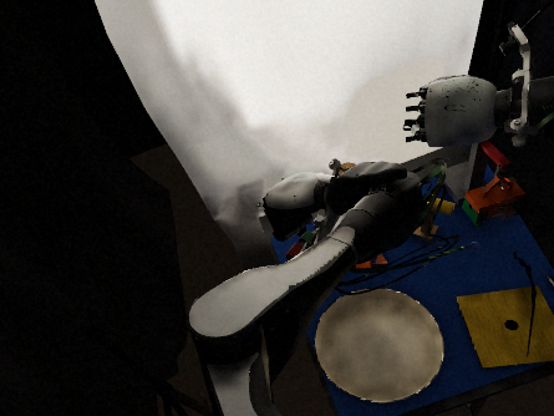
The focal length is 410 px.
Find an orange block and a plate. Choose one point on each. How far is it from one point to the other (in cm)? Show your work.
Orange block: at (508, 204), depth: about 70.7 cm
Plate: at (396, 360), depth: about 64.9 cm
Difference in the image plane: about 33.3 cm
Depth difference = 70.7 - 64.9 = 5.8 cm
Total distance = sqrt(difference in the image plane^2 + depth difference^2) = sqrt(33.3^2 + 5.8^2) = 33.8 cm
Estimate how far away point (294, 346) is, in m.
0.386
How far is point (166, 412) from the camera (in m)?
1.341
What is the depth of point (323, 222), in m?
0.579
